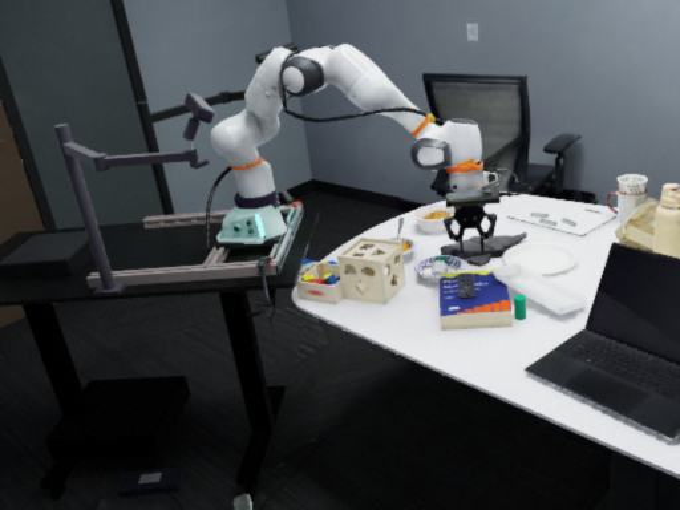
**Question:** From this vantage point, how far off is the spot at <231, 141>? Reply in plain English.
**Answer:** The distance between the lens and the spot at <231, 141> is 192 centimetres.

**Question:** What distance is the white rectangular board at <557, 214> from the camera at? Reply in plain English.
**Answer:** The white rectangular board at <557, 214> sits 230 centimetres from the camera.

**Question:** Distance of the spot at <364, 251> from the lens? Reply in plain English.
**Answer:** Measured from the camera, the spot at <364, 251> is 193 centimetres away.

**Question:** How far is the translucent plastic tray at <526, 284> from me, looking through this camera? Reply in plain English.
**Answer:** From the lens, the translucent plastic tray at <526, 284> is about 183 centimetres away.

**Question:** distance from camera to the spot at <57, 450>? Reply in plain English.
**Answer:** The spot at <57, 450> appears at a camera distance of 251 centimetres.

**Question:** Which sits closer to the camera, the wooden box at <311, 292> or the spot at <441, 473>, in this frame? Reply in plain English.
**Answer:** Comparing how far the wooden box at <311, 292> and the spot at <441, 473> are from the camera, the nearer is the wooden box at <311, 292>.

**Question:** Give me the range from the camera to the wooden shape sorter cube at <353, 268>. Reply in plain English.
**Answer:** By my estimate, the wooden shape sorter cube at <353, 268> is 198 centimetres from the camera.

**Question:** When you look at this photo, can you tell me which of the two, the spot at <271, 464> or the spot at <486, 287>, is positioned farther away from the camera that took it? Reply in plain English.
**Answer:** In this photo, of the spot at <271, 464> and the spot at <486, 287>, the more distant one is the spot at <271, 464>.

